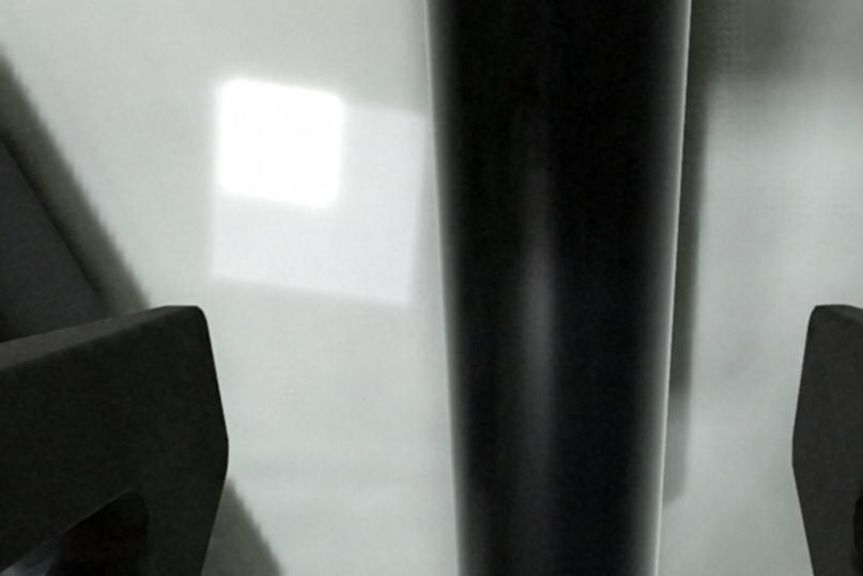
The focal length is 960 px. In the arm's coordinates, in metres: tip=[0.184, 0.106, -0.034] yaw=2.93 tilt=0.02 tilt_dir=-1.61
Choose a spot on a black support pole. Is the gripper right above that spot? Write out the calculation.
Black support pole: pixel (573, 307)
Going straight down, the gripper lands at: (520, 239)
Gap right in the image ≈ 0.006 m
Gap up in the image ≈ -0.008 m
Image right, in the arm's axes = (cos(yaw), sin(yaw)) = (cos(2.93), sin(2.93)) = (-0.978, 0.210)
Image up, in the arm's axes = (-sin(yaw), cos(yaw)) = (-0.210, -0.978)
Move = gap right * image right + gap up * image up = 0.006 * (-0.978, 0.210) + (-0.008) * (-0.210, -0.978) = (-0.004, 0.009) m
New position = tip + move = (0.184, 0.106) + (-0.004, 0.009) = (0.180, 0.115) m
Distance to move = sqrt((-0.004)^2 + 0.009^2) = 0.010 m
Lined up (within 0.02 m)? 0.010 < 0.02, so yes
